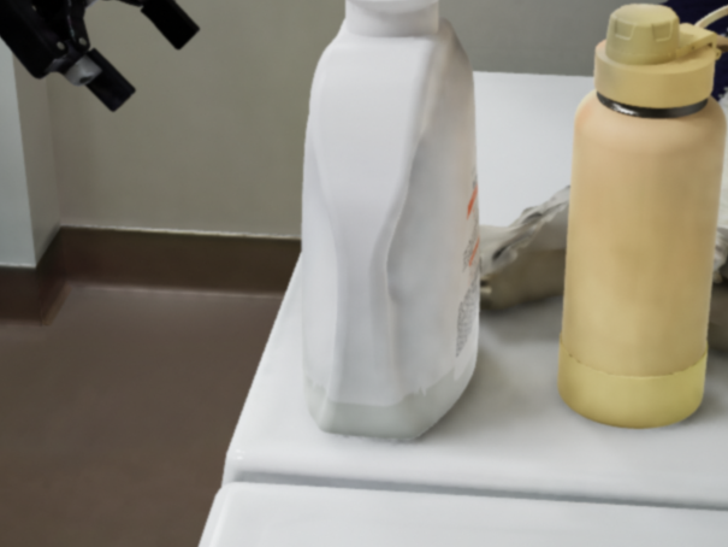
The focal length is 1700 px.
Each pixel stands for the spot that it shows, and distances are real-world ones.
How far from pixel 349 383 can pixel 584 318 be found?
5.97 inches

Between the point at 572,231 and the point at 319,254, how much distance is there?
0.156m

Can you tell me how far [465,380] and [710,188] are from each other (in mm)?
207

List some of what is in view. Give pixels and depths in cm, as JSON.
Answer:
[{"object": "laundry detergent bottle", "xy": [403, 98], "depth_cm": 97.0}, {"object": "yellow water bottle", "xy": [649, 358], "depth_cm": 104.1}]

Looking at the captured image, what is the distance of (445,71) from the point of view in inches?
40.41

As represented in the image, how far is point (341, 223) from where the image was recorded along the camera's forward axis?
38.57 inches

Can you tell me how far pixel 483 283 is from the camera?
1174 millimetres

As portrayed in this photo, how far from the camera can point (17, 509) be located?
115.14 inches

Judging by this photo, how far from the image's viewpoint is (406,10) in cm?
99.2

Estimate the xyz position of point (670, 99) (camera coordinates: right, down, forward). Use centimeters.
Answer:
(17.7, -10.0, 97.5)

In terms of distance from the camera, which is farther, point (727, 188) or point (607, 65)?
point (727, 188)

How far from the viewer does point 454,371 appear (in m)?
1.074

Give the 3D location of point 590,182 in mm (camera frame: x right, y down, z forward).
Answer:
(135, -54, 1009)

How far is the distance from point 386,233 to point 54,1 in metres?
0.266

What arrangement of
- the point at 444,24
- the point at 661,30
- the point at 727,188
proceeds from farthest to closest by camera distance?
the point at 727,188
the point at 444,24
the point at 661,30

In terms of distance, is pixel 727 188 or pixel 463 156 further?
pixel 727 188

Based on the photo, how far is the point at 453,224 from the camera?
103.0 centimetres

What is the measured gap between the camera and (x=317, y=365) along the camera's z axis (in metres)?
1.058
